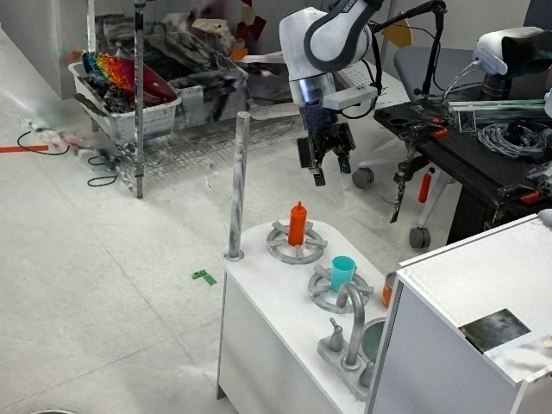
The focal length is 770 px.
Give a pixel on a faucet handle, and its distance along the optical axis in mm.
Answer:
(336, 345), 1456 mm

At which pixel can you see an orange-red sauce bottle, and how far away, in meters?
[297,237], 1.701 meters

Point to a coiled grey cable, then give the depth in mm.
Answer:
[534, 150], 1601 mm

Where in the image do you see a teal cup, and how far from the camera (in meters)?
(341,277), 1.572 meters

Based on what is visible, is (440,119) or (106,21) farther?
(106,21)

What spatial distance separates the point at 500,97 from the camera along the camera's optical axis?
184.1 centimetres

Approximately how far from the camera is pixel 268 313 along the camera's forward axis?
61.18 inches

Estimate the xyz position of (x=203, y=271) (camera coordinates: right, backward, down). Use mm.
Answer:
(-217, -2315, 194)

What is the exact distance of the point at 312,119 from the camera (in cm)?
152.7

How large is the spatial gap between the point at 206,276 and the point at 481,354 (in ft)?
4.557

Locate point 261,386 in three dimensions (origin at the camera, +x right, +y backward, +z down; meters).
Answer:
(-0.031, -1.668, 0.391)

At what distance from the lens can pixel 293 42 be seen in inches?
58.82

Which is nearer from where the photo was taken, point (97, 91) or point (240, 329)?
point (240, 329)

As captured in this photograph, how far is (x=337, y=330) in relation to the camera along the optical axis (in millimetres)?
1442

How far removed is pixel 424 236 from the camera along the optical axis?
2463mm

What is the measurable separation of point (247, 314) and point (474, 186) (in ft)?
1.776

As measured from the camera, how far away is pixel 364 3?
1.361m

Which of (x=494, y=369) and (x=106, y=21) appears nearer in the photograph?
(x=494, y=369)

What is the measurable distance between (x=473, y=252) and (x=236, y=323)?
2.270 feet

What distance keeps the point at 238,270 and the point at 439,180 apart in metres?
1.145

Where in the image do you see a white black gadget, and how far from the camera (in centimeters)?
(533, 45), 172.3 centimeters

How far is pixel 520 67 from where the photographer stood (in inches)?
68.48
